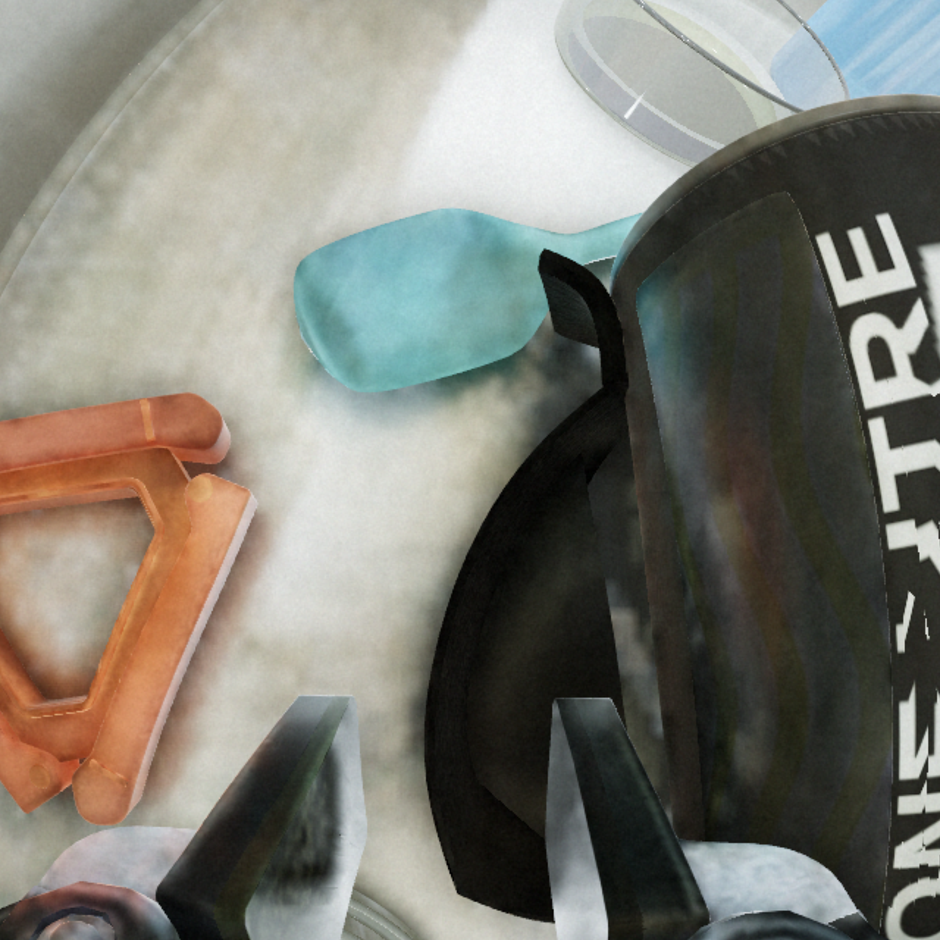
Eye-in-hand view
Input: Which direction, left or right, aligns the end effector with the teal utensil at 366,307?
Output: left
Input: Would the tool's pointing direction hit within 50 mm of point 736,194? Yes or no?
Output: no
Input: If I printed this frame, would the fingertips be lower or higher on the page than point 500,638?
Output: lower
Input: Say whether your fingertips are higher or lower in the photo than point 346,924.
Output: higher
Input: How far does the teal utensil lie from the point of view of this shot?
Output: 116 mm
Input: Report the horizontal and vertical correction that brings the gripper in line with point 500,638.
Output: right 7 mm, then up 2 mm
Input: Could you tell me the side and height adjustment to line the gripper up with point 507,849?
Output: right 8 mm, then down 36 mm
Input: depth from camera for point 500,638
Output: 109 mm
